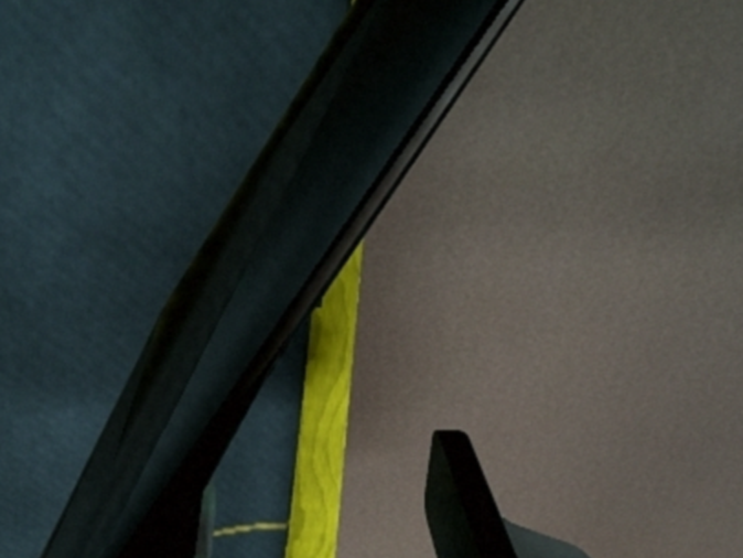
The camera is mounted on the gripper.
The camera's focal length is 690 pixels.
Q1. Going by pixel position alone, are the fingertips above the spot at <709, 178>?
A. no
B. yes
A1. A

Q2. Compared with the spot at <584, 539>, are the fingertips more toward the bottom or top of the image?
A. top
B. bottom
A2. A

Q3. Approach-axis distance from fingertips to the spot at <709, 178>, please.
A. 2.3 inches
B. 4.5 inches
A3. B

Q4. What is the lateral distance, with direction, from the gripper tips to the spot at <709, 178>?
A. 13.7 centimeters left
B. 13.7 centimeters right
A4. B

